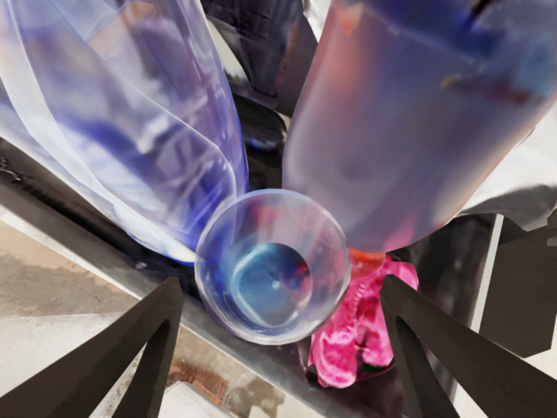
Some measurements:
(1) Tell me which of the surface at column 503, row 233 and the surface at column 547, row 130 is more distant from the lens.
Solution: The surface at column 503, row 233
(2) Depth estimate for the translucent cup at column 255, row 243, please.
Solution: 185 mm
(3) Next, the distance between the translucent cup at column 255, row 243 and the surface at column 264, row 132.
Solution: 78 mm
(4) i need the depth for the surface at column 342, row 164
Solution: 107 mm
